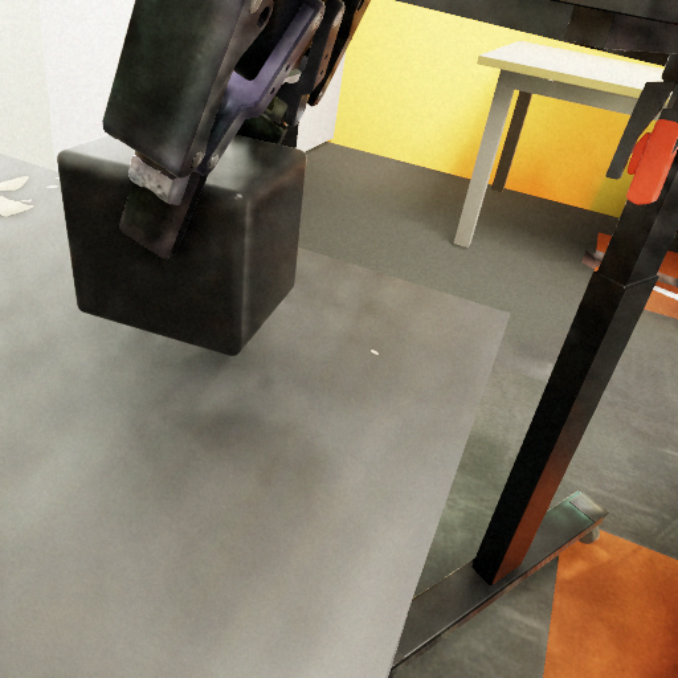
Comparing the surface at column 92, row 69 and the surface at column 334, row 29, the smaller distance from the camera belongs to the surface at column 334, row 29.
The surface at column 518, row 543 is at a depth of 37 inches.
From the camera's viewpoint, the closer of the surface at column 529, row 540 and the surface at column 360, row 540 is the surface at column 360, row 540.
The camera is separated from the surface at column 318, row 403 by 11 inches.
